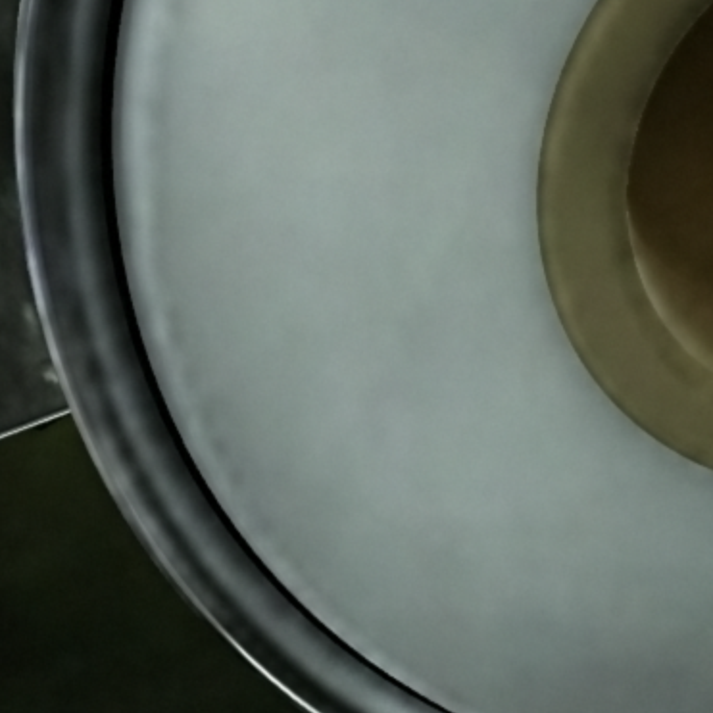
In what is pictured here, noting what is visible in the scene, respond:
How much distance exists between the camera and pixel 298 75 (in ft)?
0.234

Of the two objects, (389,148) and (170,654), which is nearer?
(389,148)

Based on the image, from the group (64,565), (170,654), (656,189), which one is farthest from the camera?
(64,565)

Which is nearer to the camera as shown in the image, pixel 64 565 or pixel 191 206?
pixel 191 206

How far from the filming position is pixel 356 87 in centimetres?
7.2

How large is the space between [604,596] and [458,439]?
0.014 metres

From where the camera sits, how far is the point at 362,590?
0.082 metres

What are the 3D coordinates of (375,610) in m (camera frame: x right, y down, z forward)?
(0.001, 0.015, 0.083)

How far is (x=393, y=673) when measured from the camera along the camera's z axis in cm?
8.5

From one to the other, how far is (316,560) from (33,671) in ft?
1.880

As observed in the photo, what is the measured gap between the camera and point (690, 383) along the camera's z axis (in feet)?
0.257

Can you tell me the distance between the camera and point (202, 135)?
72mm

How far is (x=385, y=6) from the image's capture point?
71 mm

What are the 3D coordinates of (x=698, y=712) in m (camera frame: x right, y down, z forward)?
(0.021, 0.022, 0.087)

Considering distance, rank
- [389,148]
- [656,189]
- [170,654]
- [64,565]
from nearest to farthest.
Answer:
[389,148] < [656,189] < [170,654] < [64,565]

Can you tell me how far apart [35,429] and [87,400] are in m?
0.831

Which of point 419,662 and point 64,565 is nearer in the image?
point 419,662

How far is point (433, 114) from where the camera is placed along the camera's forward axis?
0.073 m

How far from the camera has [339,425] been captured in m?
0.078

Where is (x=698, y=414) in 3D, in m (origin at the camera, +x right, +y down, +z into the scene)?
(0.019, 0.003, 0.079)

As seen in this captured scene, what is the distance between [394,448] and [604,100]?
0.073ft

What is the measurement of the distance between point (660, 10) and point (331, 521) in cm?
3.3
